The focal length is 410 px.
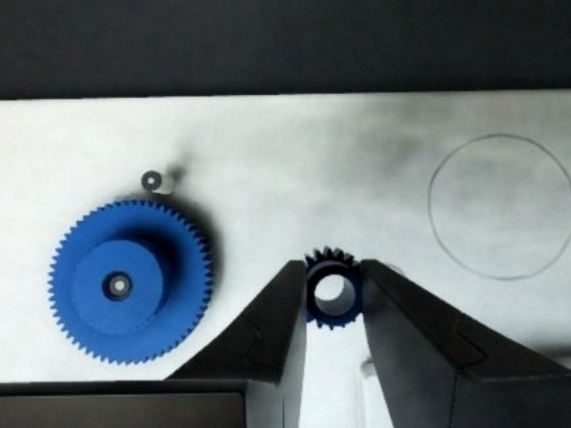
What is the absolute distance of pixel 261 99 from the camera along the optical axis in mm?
171

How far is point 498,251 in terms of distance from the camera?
0.17m

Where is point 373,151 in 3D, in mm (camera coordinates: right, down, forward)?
(37, -27, 170)

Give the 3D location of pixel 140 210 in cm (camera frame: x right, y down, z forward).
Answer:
(-5.7, -0.2, 16.1)

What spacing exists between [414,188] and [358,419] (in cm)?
9.6

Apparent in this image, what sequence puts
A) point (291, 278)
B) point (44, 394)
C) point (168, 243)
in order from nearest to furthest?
point (44, 394) < point (291, 278) < point (168, 243)

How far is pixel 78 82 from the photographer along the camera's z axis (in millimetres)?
178

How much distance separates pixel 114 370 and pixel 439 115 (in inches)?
6.71

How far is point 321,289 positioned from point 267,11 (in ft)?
0.41

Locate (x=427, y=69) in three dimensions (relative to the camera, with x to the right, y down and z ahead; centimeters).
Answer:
(6.4, -6.6, 17.6)

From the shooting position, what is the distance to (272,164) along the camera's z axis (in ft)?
0.56

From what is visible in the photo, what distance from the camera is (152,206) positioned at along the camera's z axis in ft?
0.53

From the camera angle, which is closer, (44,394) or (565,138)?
(44,394)

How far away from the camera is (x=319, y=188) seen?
0.558 feet

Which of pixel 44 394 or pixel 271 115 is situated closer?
pixel 44 394

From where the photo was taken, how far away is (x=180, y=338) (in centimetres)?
16.0

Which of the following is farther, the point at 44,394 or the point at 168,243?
the point at 168,243

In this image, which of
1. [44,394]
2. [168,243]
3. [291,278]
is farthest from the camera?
[168,243]

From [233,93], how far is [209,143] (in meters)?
0.03

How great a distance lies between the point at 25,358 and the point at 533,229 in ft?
0.70

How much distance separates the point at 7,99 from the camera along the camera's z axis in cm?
17.9

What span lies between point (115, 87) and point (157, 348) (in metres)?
0.11

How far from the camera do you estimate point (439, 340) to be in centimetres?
6.5
